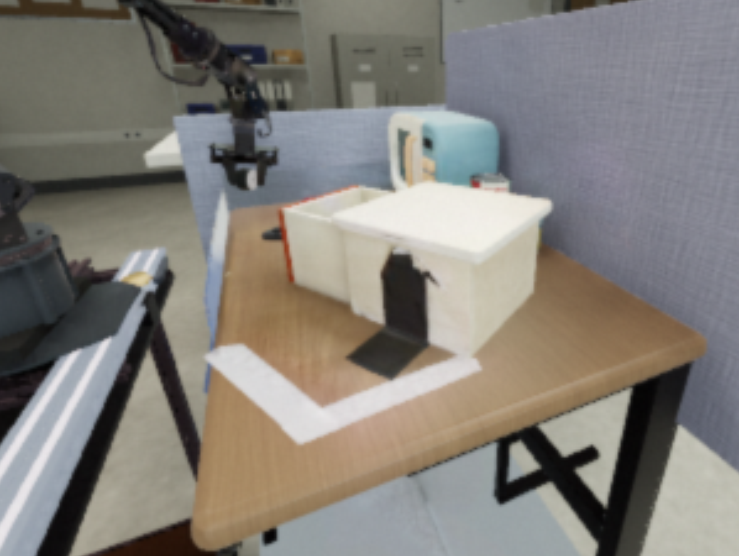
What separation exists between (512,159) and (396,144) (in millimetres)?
239

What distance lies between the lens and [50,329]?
0.433 meters

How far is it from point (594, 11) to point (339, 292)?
39.5cm

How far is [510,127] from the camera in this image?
553 mm

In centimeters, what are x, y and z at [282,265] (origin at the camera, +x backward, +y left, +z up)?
(-52.7, 9.2, 2.1)

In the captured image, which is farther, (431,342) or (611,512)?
(611,512)

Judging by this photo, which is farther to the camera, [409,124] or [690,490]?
[690,490]

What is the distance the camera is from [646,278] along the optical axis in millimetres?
370

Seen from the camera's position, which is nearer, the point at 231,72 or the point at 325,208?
the point at 325,208

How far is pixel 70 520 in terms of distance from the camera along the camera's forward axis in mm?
314

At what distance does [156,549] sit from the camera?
790 millimetres

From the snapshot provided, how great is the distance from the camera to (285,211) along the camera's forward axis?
43.8 centimetres

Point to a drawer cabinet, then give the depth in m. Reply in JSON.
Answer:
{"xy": [443, 292], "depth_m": 0.316}

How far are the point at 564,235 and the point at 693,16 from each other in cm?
26.9

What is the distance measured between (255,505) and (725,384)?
37.7 cm

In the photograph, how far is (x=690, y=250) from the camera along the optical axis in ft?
1.031

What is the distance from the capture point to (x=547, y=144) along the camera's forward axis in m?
0.479

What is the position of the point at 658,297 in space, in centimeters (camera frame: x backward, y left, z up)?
(-36.0, -29.4, -1.8)
